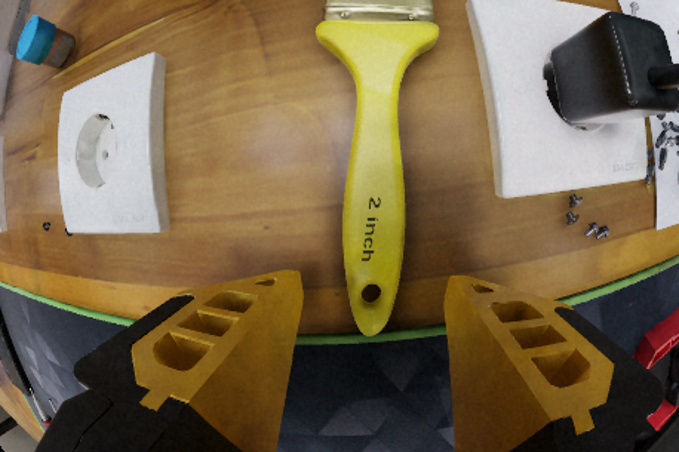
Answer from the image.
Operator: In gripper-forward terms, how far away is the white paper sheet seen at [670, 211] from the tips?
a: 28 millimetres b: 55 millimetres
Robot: a: 28 millimetres
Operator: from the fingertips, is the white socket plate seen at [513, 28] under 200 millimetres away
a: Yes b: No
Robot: a: Yes
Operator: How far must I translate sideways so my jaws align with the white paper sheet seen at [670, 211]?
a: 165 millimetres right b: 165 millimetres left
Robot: a: 165 millimetres right
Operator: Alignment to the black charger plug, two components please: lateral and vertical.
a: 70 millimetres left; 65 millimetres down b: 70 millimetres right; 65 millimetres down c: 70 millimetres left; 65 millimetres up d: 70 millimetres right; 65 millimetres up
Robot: d: 70 millimetres right; 65 millimetres up
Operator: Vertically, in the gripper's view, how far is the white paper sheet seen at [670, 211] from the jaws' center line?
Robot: 11 millimetres up
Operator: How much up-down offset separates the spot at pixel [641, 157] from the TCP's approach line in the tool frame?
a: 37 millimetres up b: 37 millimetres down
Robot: a: 37 millimetres up
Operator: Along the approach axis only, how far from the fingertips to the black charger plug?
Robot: 16 millimetres
